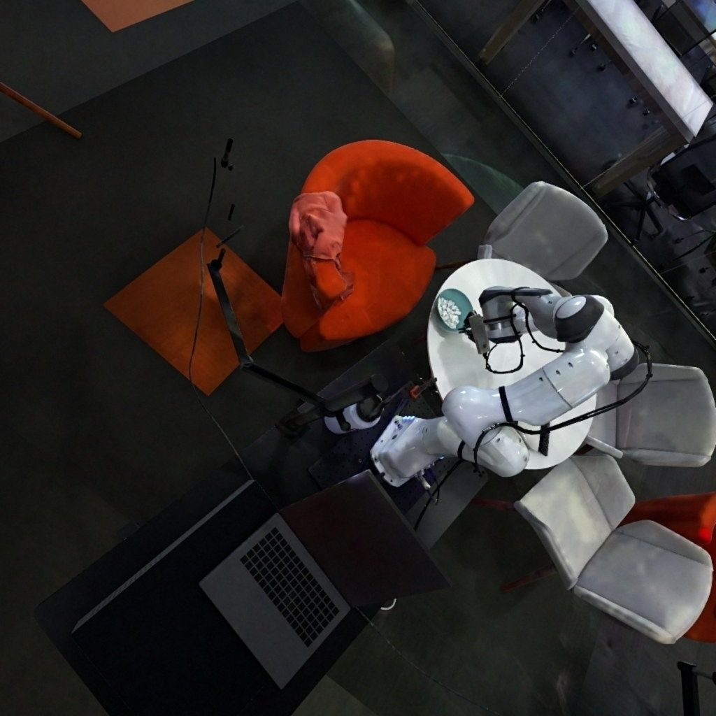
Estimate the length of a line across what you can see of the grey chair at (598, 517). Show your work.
Actual size ≈ 63.7 cm
Opposite edges: (574, 594), (617, 463)
Size in pixels = √((617 − 574)² + (594 − 463)²) = 138 px
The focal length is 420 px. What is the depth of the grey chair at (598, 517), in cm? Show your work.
Distance from the camera = focal length × actual size ÷ size in pixels = 420 × 63.7 ÷ 138 = 193.9 cm
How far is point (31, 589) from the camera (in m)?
1.522
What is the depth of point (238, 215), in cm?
223.7
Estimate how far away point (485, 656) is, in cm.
217.0
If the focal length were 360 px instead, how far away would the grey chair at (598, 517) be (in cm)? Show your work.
Distance from the camera = focal length × actual size ÷ size in pixels = 360 × 63.7 ÷ 138 = 166.2 cm
